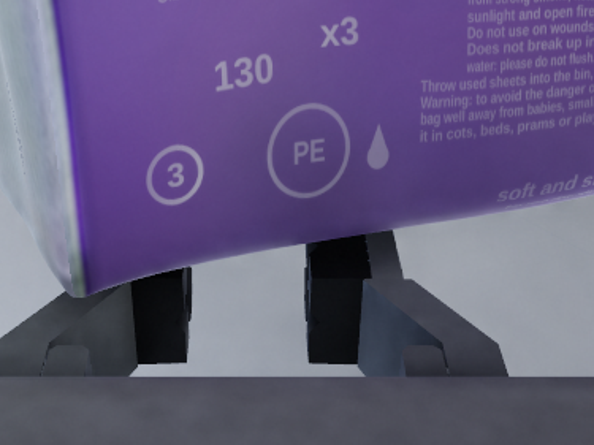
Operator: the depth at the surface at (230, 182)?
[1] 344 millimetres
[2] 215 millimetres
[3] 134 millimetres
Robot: [3] 134 millimetres
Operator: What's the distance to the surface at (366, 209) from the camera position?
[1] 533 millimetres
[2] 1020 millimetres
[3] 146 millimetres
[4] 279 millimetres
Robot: [3] 146 millimetres
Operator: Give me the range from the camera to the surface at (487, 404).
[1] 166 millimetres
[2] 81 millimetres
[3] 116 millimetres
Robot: [3] 116 millimetres
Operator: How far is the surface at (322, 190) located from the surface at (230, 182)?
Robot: 15 millimetres
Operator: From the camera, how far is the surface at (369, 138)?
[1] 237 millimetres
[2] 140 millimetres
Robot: [2] 140 millimetres
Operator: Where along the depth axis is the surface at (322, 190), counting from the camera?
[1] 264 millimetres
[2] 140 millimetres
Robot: [2] 140 millimetres
